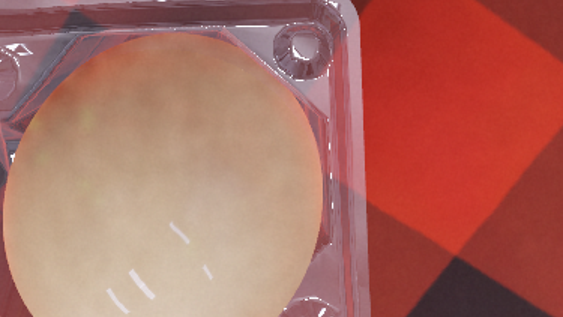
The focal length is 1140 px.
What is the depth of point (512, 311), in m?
0.220
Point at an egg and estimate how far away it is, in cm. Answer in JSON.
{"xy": [183, 272], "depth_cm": 13.9}
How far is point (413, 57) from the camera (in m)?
0.196
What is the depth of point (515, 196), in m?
0.209
